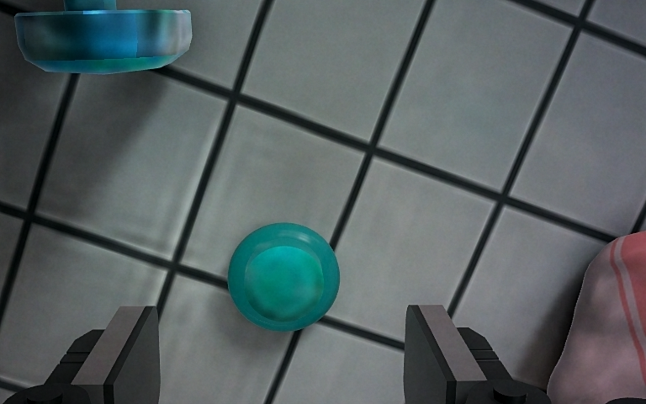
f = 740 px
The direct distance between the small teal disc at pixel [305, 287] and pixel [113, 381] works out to 8 cm.
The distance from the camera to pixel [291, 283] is 19 cm.
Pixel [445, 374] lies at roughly 12 cm from the camera.
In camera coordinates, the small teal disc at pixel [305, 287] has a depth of 19 cm.
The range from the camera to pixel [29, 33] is 14 cm.
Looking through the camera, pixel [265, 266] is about 19 cm away.
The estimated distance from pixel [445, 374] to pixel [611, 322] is 8 cm.
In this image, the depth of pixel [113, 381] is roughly 12 cm.
